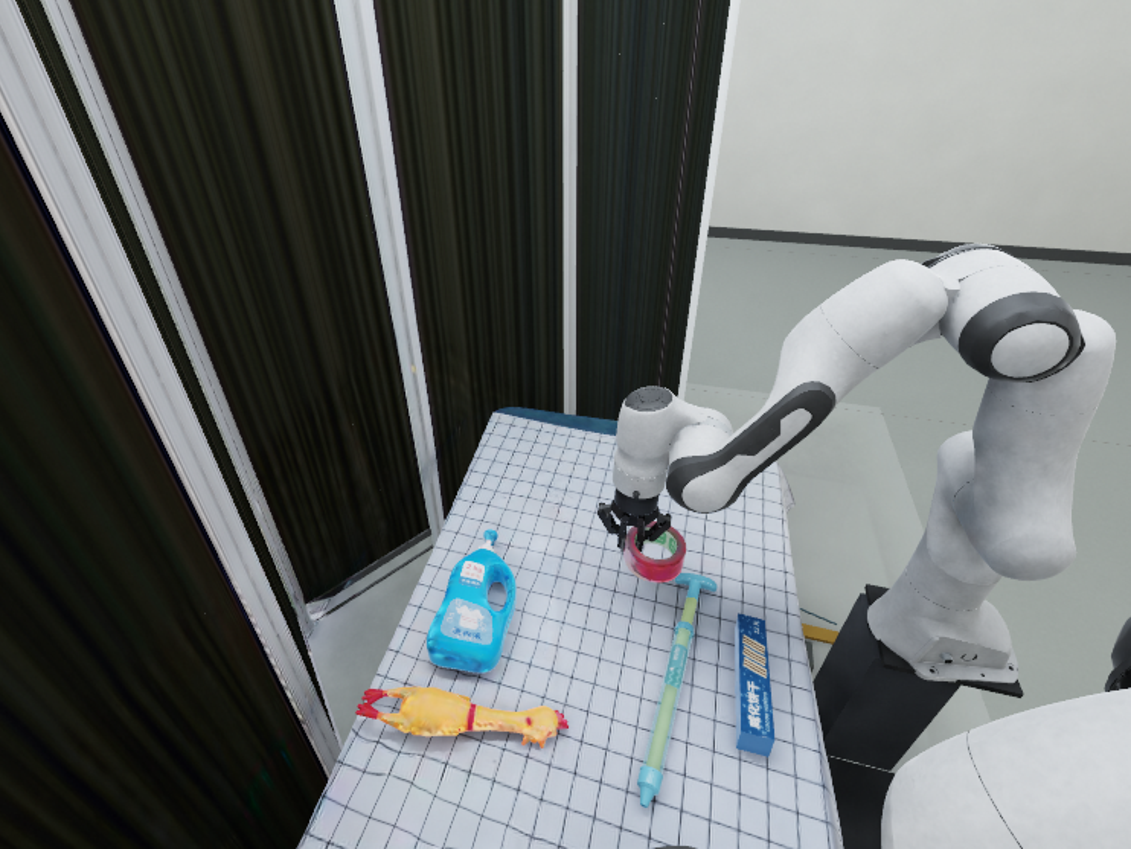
The length of the blue bottle near x=462, y=610 is about 0.223 m.
The distance of the orange rubber chicken near x=416, y=701 from the blue bottle near x=462, y=610 is about 0.173 m.
The blue bottle near x=462, y=610 measures 0.131 m across.
By my estimate, the blue bottle near x=462, y=610 is 1.053 m from the camera.
Between the red tape roll and the blue box, the one lying at greater depth is the red tape roll.
